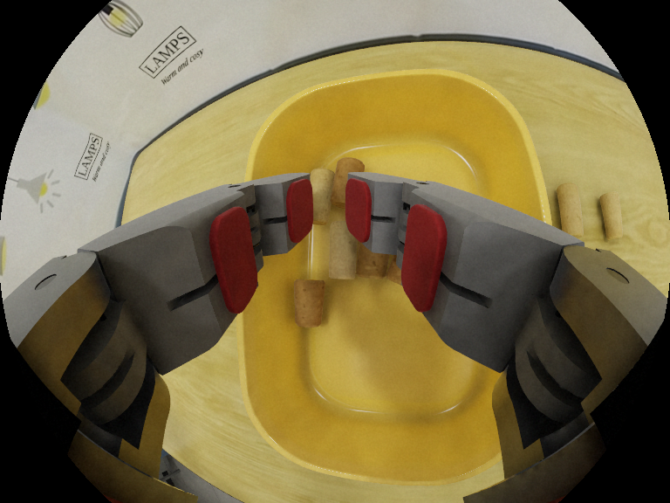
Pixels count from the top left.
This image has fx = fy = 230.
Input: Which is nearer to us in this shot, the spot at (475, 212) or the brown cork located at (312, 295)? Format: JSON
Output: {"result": "spot at (475, 212)"}
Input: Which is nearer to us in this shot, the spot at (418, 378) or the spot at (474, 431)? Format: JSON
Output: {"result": "spot at (474, 431)"}
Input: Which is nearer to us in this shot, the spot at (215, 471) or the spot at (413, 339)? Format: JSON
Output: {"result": "spot at (413, 339)"}
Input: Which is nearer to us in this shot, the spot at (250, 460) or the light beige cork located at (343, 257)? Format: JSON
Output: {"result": "light beige cork located at (343, 257)"}
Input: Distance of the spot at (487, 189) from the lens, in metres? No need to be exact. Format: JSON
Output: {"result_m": 0.14}
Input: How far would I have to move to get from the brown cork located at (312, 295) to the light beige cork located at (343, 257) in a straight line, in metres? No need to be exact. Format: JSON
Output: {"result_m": 0.03}
